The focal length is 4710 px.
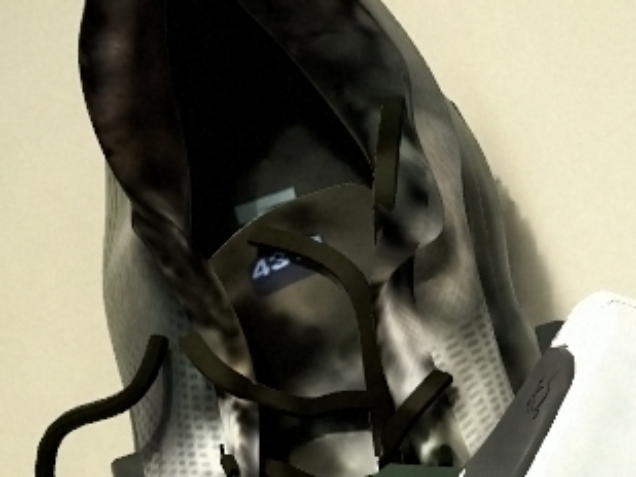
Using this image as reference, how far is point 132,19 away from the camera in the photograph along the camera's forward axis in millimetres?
1034

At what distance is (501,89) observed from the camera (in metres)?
1.127

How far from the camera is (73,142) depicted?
3.789 feet

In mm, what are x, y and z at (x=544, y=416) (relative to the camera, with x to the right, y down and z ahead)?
(37, 29, 776)

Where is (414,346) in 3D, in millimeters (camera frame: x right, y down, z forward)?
(20, 22, 979)

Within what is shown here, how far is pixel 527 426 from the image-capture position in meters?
0.784

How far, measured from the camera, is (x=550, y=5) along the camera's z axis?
1.138 metres

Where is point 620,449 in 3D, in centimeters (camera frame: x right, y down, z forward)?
(5.0, 3.5, 77.4)

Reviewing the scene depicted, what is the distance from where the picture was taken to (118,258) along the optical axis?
1025mm

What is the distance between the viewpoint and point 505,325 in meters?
1.058

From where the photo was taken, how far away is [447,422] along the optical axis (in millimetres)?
976

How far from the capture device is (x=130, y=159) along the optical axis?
1.026m

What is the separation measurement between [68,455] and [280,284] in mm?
115

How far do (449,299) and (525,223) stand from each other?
117 millimetres
